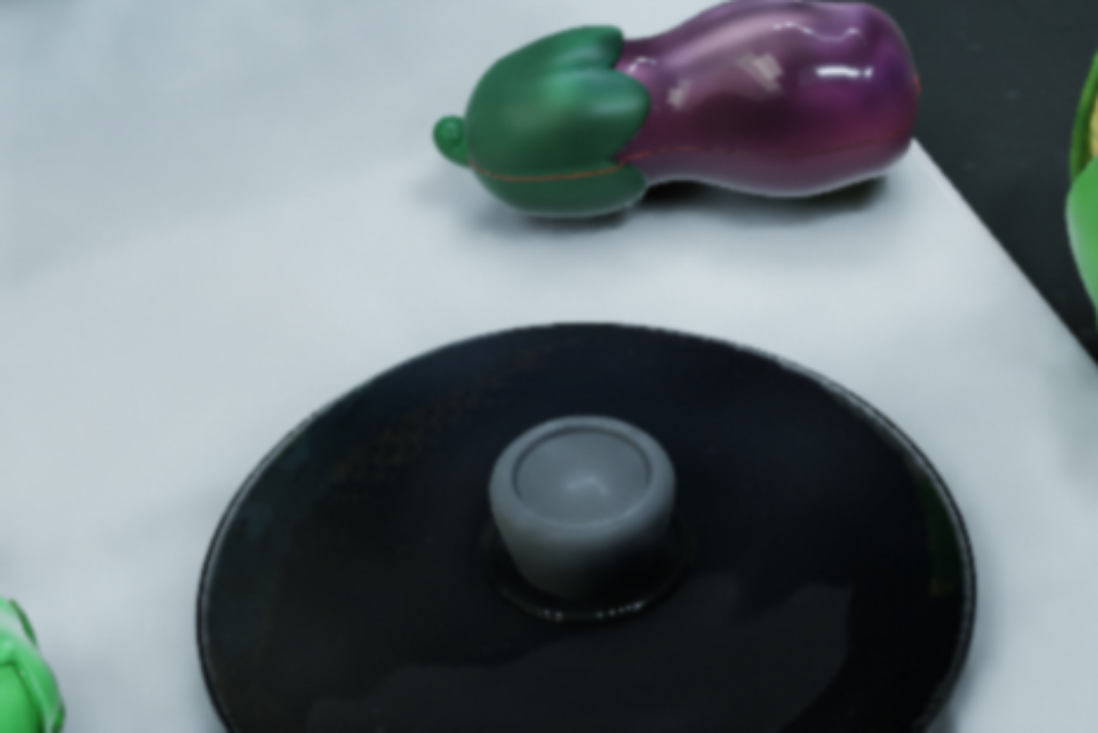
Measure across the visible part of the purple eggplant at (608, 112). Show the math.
Real span ≈ 8.2 cm
Opposite edges: (433, 129), (917, 83)
Apparent span = √((917 − 433)² + (129 − 83)²) = 486 px
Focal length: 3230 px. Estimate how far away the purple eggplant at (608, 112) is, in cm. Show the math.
Depth = focal length × real span / apparent span = 3230 × 8.2 / 486 = 54.5 cm
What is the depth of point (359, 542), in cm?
48.2
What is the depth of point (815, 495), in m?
0.49
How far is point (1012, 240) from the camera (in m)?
0.56
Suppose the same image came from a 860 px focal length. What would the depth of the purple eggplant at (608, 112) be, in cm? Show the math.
Depth = focal length × real span / apparent span = 860 × 8.2 / 486 = 14.5 cm
